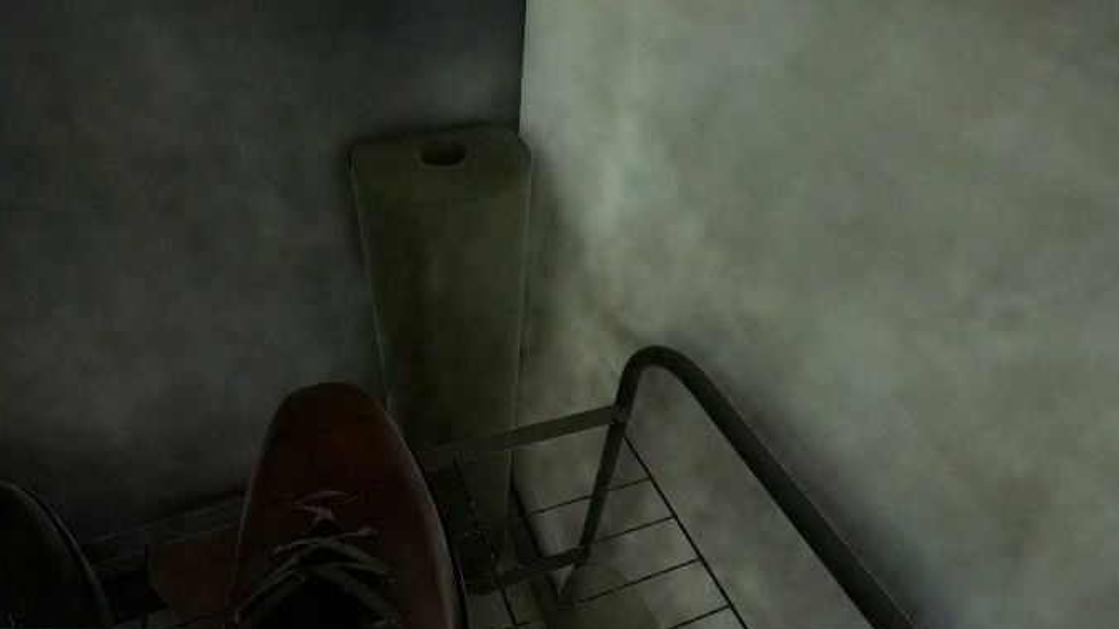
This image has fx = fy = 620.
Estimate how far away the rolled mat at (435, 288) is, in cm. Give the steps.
Actual size ≈ 13.3 cm
Opposite edges: (371, 298), (524, 275)
Size in pixels = √((524 - 371)² + (298 - 275)²) = 155 px
Depth = focal length · actual size / size in pixels = 620 · 13.3 / 155 = 53.2 cm
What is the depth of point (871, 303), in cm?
23.3
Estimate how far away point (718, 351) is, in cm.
33.1
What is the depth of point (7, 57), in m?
0.373
